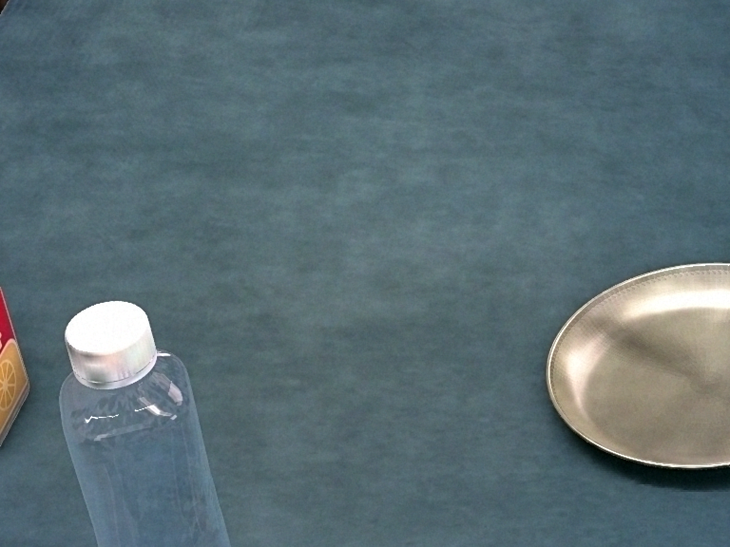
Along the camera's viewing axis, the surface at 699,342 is 110.5 cm out.
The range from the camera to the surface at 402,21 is 136.8 cm.
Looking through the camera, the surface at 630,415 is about 107.3 cm away.
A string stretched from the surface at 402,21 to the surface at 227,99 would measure 11.2 cm.
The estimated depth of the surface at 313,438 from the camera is 109.4 cm.
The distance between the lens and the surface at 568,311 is 113.9 cm.
